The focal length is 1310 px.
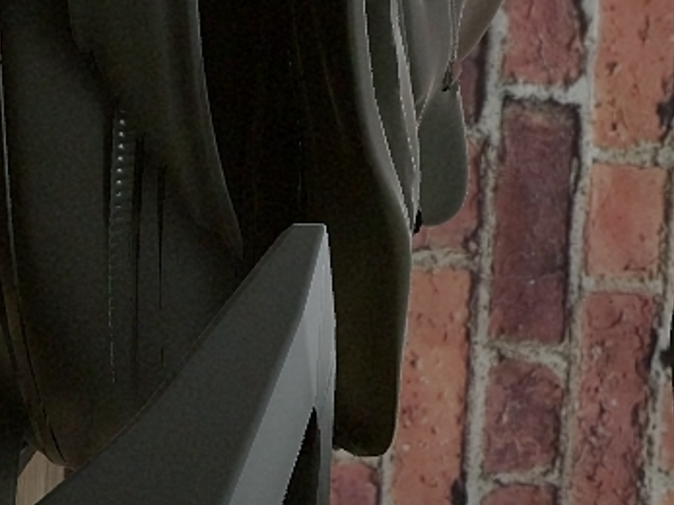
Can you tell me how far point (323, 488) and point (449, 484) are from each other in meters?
0.937

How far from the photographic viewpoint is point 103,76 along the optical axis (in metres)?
0.281

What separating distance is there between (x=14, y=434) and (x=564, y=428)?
70.7cm

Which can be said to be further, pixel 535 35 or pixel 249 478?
pixel 535 35

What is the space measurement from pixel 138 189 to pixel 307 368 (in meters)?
0.208

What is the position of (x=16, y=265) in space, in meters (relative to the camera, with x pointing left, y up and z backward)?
(0.068, -0.003, -0.287)

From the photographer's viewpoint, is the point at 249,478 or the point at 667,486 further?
the point at 667,486

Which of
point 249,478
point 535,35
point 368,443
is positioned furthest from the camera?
point 535,35

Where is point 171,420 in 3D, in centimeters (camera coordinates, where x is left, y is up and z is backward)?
(0.9, -0.9, -7.6)

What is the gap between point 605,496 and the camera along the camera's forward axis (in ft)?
3.348

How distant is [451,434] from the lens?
3.333ft

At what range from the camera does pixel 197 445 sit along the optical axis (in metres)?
0.073

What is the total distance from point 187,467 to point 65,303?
0.230 m

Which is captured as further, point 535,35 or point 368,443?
point 535,35

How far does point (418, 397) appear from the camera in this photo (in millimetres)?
1012

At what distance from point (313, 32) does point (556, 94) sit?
69.8 cm

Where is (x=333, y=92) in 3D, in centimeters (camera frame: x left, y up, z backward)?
(0.1, 3.5, -28.9)

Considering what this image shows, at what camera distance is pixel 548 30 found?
955 millimetres

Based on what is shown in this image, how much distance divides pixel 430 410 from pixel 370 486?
0.076 m

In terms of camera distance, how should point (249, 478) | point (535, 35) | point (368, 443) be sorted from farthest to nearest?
1. point (535, 35)
2. point (368, 443)
3. point (249, 478)

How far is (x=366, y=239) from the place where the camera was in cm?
32.1

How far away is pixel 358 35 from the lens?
0.918ft

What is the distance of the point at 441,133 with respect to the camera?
53.6 centimetres
